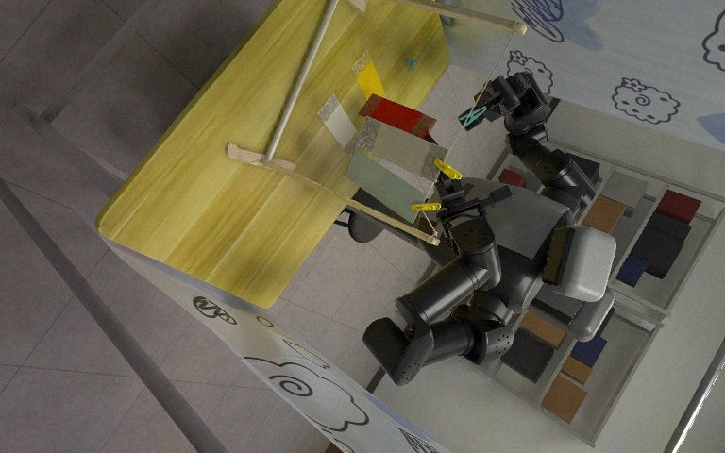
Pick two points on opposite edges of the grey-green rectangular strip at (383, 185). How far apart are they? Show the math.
True span ≈ 6.8 cm
Opposite edges: (375, 198), (392, 172)
Span in the image = √((392 − 375)² + (198 − 172)²) = 31 px
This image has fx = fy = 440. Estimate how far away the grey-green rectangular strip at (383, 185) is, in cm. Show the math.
Depth = focal length × true span / span in the image = 440 × 6.8 / 31 = 96.5 cm
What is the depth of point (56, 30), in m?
1.246
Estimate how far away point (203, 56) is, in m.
1.602
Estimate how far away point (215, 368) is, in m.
2.440
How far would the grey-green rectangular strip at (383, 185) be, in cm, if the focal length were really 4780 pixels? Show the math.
Depth = focal length × true span / span in the image = 4780 × 6.8 / 31 = 1048.5 cm
